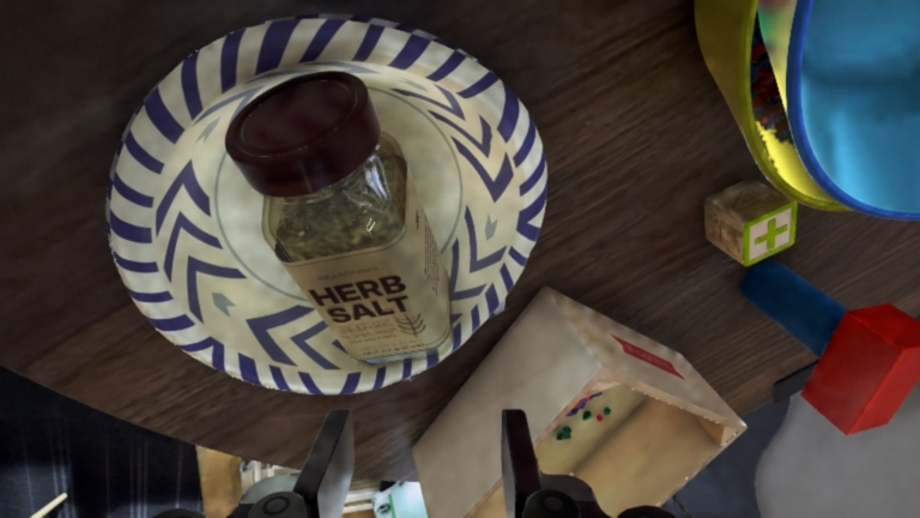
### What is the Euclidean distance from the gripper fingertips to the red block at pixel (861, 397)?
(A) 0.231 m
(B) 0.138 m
(A)

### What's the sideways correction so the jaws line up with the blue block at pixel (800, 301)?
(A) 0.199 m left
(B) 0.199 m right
(B)

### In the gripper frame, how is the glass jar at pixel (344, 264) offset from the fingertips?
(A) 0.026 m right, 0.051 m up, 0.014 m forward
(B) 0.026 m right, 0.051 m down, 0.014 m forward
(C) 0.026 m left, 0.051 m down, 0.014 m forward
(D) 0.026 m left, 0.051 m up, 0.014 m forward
(D)

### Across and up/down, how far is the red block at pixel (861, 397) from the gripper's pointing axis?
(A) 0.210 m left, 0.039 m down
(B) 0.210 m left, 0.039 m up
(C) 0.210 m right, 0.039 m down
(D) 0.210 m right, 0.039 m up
(C)

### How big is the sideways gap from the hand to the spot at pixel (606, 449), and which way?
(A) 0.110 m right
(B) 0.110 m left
(A)

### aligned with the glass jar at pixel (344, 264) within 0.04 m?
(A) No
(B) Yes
(A)

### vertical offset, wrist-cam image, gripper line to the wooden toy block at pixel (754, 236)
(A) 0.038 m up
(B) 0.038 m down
(A)

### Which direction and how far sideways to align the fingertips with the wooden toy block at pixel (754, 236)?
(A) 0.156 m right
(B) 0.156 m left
(A)

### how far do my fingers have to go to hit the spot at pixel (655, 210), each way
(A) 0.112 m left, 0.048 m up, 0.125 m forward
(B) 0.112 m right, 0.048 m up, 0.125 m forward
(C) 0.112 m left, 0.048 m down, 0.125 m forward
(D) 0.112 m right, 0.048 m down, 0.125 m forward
(B)

